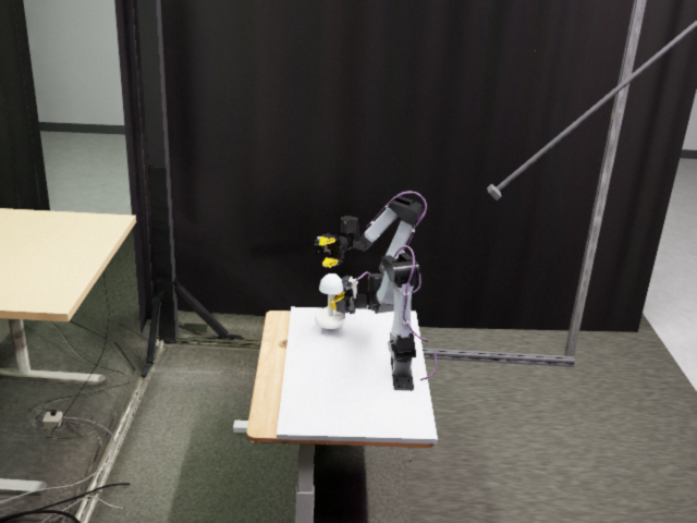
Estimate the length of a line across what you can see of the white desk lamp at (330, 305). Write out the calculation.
Physical size ~ 20.8 cm
Edges: (330, 273), (330, 328)
Size in pixels = 328 - 273 = 55 px
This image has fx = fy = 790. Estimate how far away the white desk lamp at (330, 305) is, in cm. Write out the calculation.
Depth = focal length * physical size / size in pixels = 790 * 20.8 / 55 = 298.8 cm
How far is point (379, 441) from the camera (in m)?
2.458
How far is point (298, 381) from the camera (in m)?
2.697
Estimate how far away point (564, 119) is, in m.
3.751
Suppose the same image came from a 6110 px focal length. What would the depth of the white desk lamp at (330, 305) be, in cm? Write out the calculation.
Depth = focal length * physical size / size in pixels = 6110 * 20.8 / 55 = 2310.7 cm
